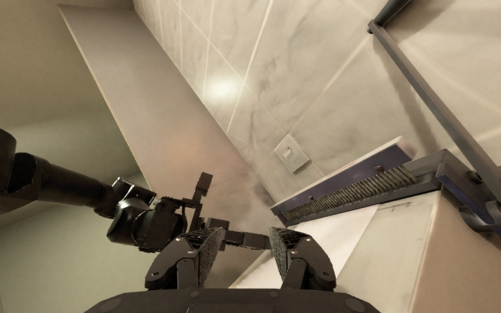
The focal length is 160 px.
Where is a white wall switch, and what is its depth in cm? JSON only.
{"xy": [300, 153], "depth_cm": 54.9}
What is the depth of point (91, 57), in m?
0.888
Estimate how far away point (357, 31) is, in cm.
32.2
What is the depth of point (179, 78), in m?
1.029
